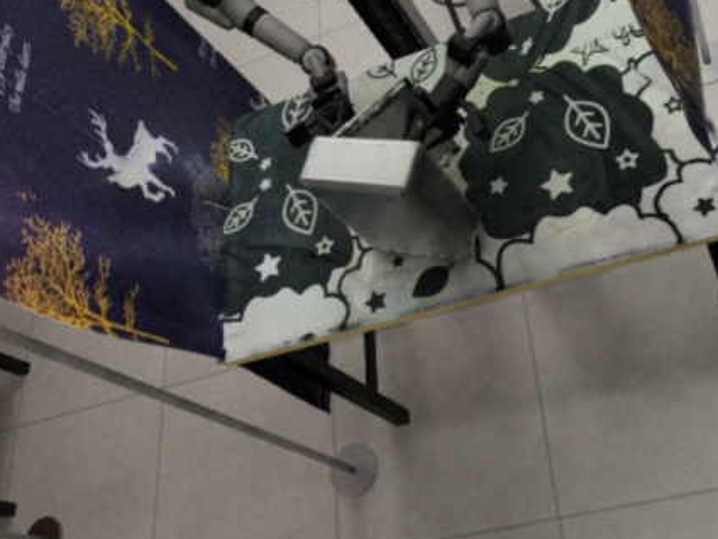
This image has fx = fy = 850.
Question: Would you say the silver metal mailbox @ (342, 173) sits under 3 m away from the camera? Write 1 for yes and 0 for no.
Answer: 1

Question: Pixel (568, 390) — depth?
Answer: Depth: 2.13 m.

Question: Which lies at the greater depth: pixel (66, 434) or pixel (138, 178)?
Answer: Pixel (66, 434) is more distant.

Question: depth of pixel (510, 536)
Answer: I'd estimate 2.06 m.

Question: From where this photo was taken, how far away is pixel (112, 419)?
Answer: Roughly 2.83 m.

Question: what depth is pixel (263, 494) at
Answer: About 2.45 m from the camera.

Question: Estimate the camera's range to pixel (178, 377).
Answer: Approximately 2.77 m.

